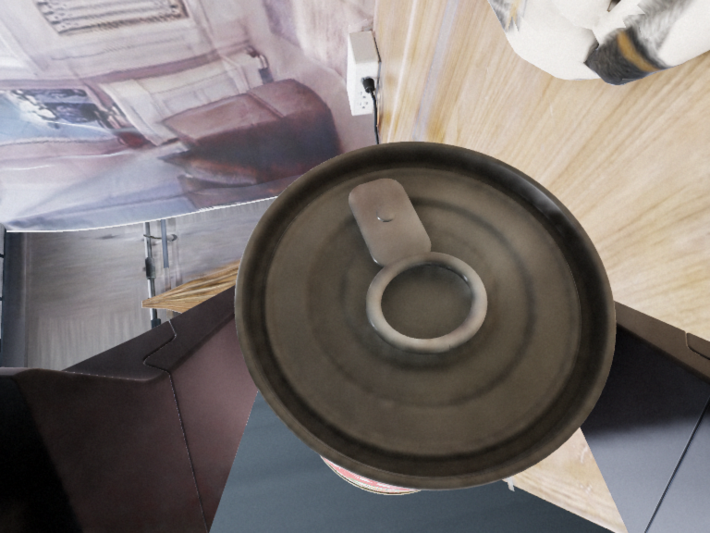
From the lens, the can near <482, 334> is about 78 mm away.
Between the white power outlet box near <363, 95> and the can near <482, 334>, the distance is 816 mm.
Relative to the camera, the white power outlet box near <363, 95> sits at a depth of 822 mm.
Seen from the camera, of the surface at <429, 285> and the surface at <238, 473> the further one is the surface at <238, 473>.
